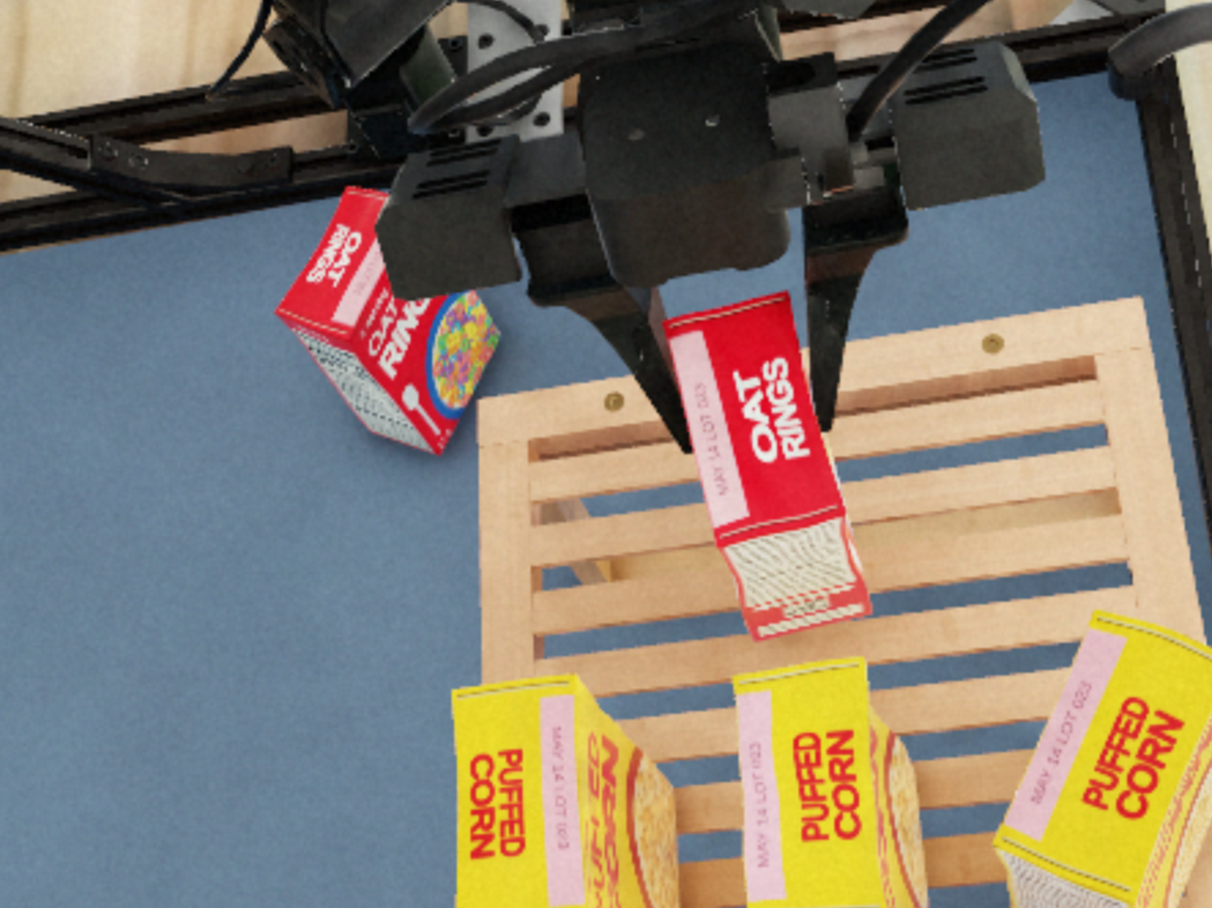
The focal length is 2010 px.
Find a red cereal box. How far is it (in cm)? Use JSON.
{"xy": [794, 531], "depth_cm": 57.2}
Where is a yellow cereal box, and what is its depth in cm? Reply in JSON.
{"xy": [581, 851], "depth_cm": 56.8}
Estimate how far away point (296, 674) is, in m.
0.949
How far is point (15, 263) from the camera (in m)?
1.101
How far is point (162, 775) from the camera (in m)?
0.945
